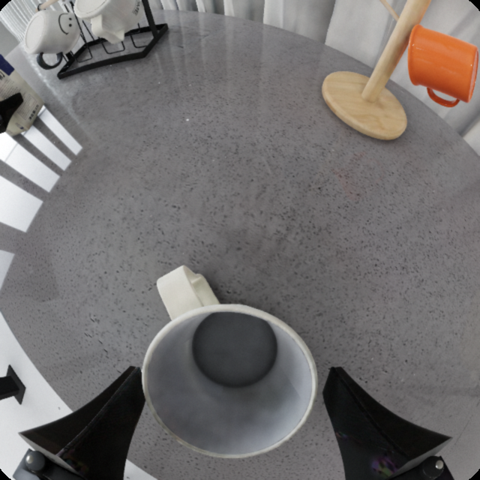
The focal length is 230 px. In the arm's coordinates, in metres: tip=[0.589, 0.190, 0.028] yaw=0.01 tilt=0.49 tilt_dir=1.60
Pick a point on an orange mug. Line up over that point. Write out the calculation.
Orange mug: at (427, 66)
Spot straight below the gripper: (237, 352)
Gap right in the image ≈ 0.177 m
Gap up in the image ≈ 0.232 m
Image right, in the arm's axes = (cos(yaw), sin(yaw)) = (cos(0.01), sin(0.01)) = (1.000, 0.010)
Image up, in the arm's axes = (-sin(yaw), cos(yaw)) = (-0.010, 1.000)
Move = gap right · image right + gap up · image up = 0.177 · (1.000, 0.010) + 0.232 · (-0.010, 1.000) = (0.175, 0.234) m
New position = tip + move = (0.589, 0.190) + (0.175, 0.234) = (0.764, 0.424) m
Distance to move = √(0.175² + 0.234²) = 0.292 m
Lined up before moving (within 0.02 m)? 0.292 ≥ 0.02, so no
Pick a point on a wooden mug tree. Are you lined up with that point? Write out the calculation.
Wooden mug tree: at (363, 98)
Spot straight below the gripper: (237, 352)
Gap right in the image ≈ 0.167 m
Gap up in the image ≈ 0.288 m
Image right, in the arm's axes = (cos(yaw), sin(yaw)) = (cos(0.01), sin(0.01)) = (1.000, 0.010)
Image up, in the arm's axes = (-sin(yaw), cos(yaw)) = (-0.010, 1.000)
Move = gap right · image right + gap up · image up = 0.167 · (1.000, 0.010) + 0.288 · (-0.010, 1.000) = (0.164, 0.290) m
New position = tip + move = (0.589, 0.190) + (0.164, 0.290) = (0.753, 0.480) m
Distance to move = √(0.164² + 0.290²) = 0.333 m
Lined up (within 0.02 m)? 0.333 ≥ 0.02, so no
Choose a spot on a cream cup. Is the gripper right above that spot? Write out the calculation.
Cream cup: at (219, 403)
Spot straight below the gripper: (237, 352)
Gap right in the image ≈ -0.012 m
Gap up in the image ≈ -0.031 m
Image right, in the arm's axes = (cos(yaw), sin(yaw)) = (cos(0.01), sin(0.01)) = (1.000, 0.010)
Image up, in the arm's axes = (-sin(yaw), cos(yaw)) = (-0.010, 1.000)
Move = gap right · image right + gap up · image up = -0.012 · (1.000, 0.010) + (-0.031) · (-0.010, 1.000) = (-0.012, -0.031) m
New position = tip + move = (0.589, 0.190) + (-0.012, -0.031) = (0.577, 0.159) m
Distance to move = √((-0.012)² + (-0.031)²) = 0.033 m
Lined up (within 0.02 m)? 0.033 ≥ 0.02, so no
